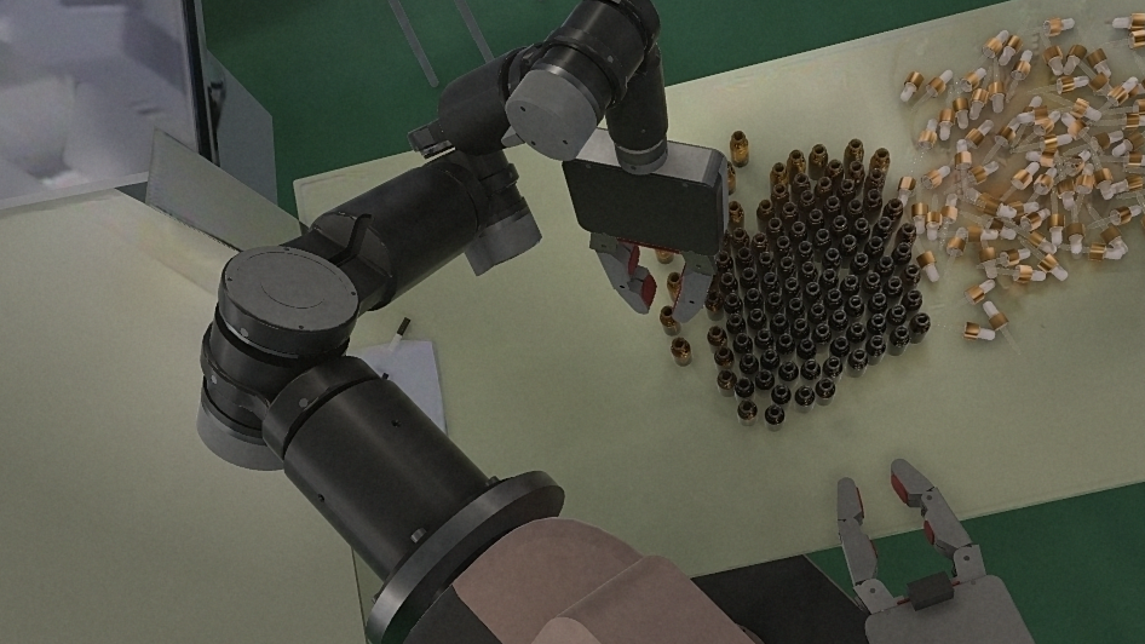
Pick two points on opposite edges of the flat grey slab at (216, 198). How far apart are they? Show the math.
Actual span ≈ 8.4 cm
Endpoints: (196, 231), (232, 176)
Span in pixels = √((232 - 196)² + (231 - 176)²) = 66 px
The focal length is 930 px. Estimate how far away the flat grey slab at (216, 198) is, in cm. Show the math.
Distance = focal length · actual span / span in pixels = 930 · 8.4 / 66 = 118.4 cm
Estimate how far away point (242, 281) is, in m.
0.64
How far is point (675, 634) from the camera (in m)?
0.37
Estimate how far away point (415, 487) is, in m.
0.62
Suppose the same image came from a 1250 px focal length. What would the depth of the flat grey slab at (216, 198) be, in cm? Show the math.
Distance = focal length · actual span / span in pixels = 1250 · 8.4 / 66 = 159.1 cm
